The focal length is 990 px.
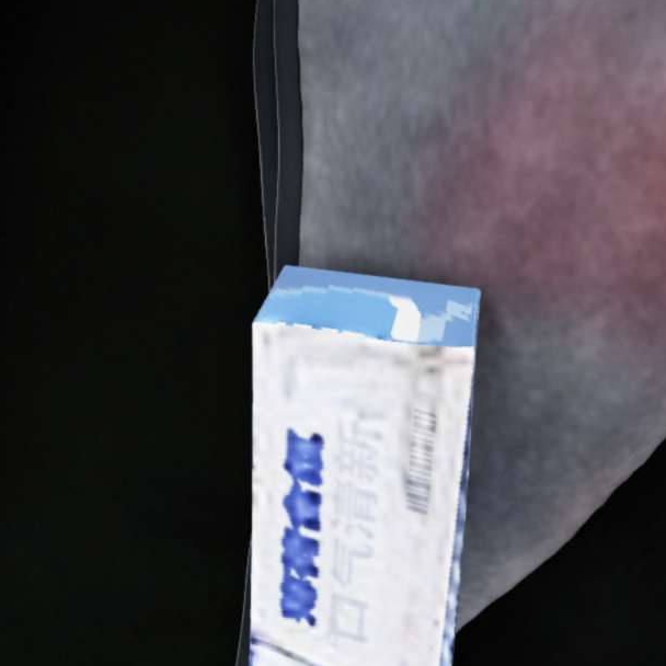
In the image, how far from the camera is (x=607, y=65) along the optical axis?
242 mm

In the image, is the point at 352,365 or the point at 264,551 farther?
the point at 264,551

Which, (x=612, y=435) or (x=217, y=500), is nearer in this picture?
(x=612, y=435)

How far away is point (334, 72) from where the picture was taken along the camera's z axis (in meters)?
0.27

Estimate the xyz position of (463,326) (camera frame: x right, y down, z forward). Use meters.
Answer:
(0.032, -0.001, 0.245)

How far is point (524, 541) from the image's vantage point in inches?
11.13

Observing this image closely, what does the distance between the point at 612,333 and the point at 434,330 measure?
55mm

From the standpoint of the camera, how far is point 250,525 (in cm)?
33.0

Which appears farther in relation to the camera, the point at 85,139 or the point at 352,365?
the point at 85,139

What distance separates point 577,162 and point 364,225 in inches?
2.49

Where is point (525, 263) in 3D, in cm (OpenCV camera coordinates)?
(5.2, -1.9, 26.9)

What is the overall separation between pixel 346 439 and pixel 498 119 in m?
0.09

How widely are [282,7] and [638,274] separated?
0.391 feet

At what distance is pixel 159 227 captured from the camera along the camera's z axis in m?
0.32

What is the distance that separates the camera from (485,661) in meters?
0.32

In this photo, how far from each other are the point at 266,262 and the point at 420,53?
0.08 meters

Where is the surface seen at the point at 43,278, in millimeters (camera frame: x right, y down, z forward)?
(-95, -18, 328)

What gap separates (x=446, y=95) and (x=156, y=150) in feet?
0.32

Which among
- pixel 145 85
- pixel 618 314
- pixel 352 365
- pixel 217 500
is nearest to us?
pixel 352 365

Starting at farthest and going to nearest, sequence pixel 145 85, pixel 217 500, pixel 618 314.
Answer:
pixel 217 500 → pixel 145 85 → pixel 618 314

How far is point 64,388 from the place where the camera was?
13.21 inches

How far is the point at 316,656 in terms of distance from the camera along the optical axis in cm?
27.1

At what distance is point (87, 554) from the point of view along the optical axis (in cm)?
34.8
